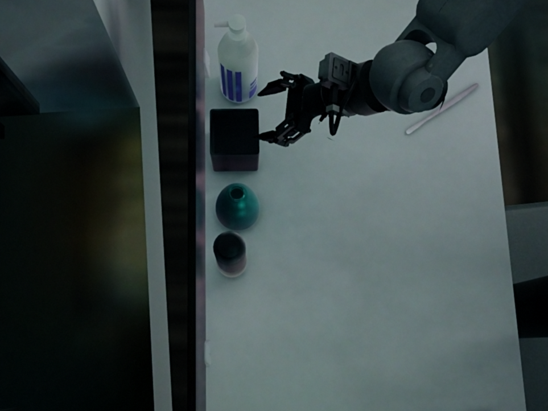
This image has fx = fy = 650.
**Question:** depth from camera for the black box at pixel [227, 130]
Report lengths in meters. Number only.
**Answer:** 1.256

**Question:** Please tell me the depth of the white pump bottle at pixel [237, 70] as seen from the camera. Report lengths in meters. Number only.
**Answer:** 1.124

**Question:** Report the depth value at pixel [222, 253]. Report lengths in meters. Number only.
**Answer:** 1.008

